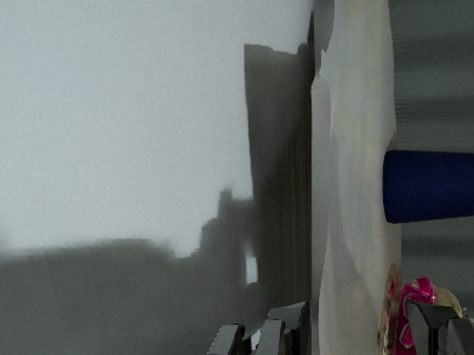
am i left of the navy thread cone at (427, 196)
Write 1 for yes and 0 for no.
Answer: 1
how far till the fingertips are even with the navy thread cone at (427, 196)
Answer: 17.5 centimeters
